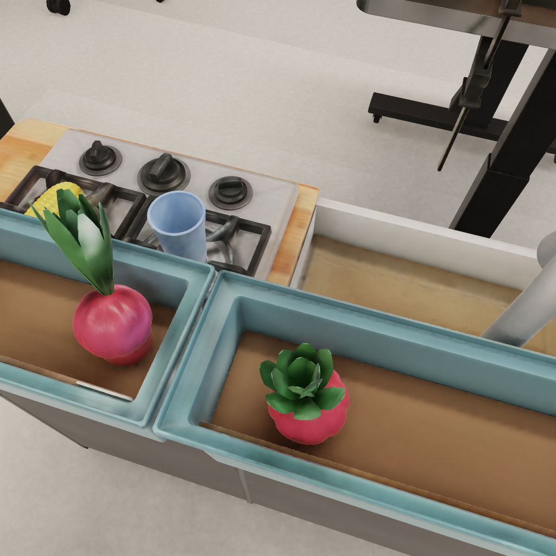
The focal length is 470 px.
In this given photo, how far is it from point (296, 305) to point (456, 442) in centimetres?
12.8

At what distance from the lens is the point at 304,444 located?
0.28 meters

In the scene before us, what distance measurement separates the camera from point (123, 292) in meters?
0.28

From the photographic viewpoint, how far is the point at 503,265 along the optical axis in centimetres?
53.9

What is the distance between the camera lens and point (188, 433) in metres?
0.24

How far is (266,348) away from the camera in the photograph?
314 mm

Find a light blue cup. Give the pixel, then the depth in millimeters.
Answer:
[186, 213], 438 millimeters

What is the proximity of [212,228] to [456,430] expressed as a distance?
0.978 ft

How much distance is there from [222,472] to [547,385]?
475 mm

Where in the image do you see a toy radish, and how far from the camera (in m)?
(101, 326), 0.265 m

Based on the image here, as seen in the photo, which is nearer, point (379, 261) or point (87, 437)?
point (379, 261)

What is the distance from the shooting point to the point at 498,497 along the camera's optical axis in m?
0.27

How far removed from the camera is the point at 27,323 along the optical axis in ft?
1.05

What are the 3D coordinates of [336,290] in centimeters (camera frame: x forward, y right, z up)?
(56.7, 7.1, -1.5)

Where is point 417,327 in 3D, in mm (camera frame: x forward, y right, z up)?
(273, 81, -29)

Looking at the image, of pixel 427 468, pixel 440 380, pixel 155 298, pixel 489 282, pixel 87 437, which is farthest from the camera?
pixel 87 437

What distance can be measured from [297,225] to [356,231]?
9.0 cm

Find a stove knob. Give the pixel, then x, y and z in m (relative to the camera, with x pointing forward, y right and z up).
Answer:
(158,171), at (0.504, -0.128, 0.114)

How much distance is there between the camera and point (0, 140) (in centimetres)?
57.2

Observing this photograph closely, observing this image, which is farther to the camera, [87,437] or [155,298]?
[87,437]
